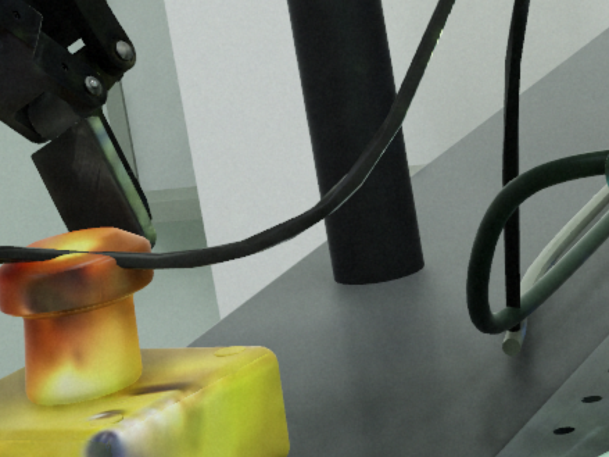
estimated depth of the spot at (556, 14) (cm): 248
the spot at (398, 334) distance to camera (cm): 91
depth order the spot at (559, 241) vs the spot at (389, 447) - farther: spot at (559, 241)
the spot at (6, 293) observed depth (cm): 69
estimated 3D distance, the spot at (556, 14) to the spot at (6, 293) (cm): 183
the spot at (602, 160) distance from viewpoint (cm): 71
depth at the spot at (29, 400) (cm): 70
distance from the spot at (29, 400) to the spot at (389, 447) (cm): 13
